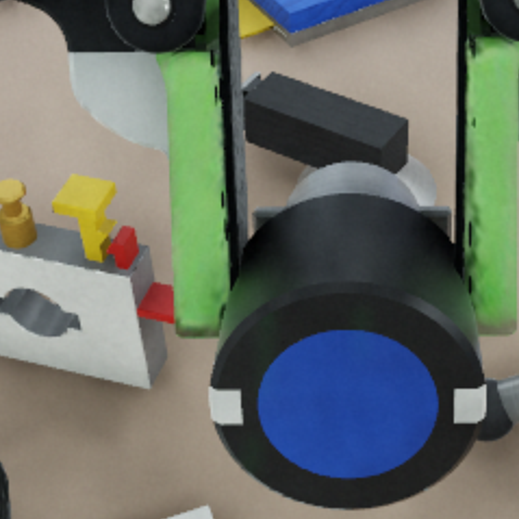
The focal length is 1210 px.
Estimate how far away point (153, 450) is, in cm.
40.1
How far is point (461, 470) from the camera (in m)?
0.395
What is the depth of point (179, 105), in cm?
15.2
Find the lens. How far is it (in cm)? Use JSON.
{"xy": [346, 276], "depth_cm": 14.2}
